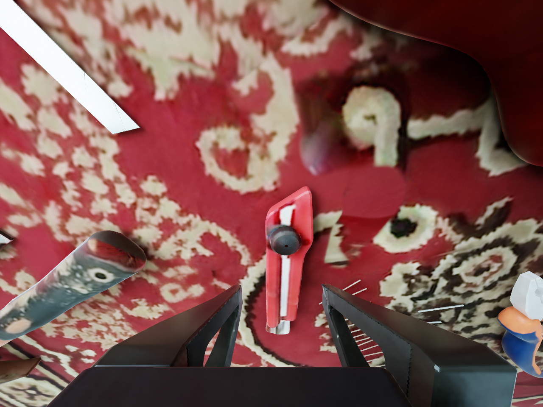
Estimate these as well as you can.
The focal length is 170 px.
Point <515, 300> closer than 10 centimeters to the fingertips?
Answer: no
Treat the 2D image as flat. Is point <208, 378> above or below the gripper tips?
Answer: below
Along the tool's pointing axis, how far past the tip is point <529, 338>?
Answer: 2 centimeters
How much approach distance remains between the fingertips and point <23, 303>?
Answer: 1 centimeter
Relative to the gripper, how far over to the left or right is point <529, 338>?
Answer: right 21 centimeters
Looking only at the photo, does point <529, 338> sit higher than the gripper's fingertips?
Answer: no
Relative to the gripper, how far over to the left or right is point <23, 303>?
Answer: left 19 centimeters
